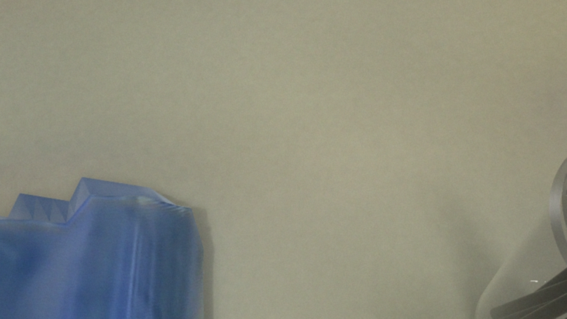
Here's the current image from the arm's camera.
Q1. Guess how far point <119, 213> is from the lens.
(1) 38.0 cm (2) 62.6 cm (3) 23.0 cm
A1. 1

Q2. Guess how far point <76, 233> is from the lens.
(1) 87.3 cm (2) 57.2 cm (3) 37.4 cm (4) 24.5 cm
A2. 3

Q3. Guess how far point <31, 268> is from the lens.
(1) 36.3 cm (2) 18.9 cm
A3. 1

Q4. Guess how far point <7, 291> is from the lens.
(1) 35.6 cm (2) 10.9 cm (3) 19.7 cm
A4. 1

Q5. Guess how far point <52, 277> is from the lens.
(1) 17.9 cm (2) 35.7 cm (3) 71.6 cm
A5. 2

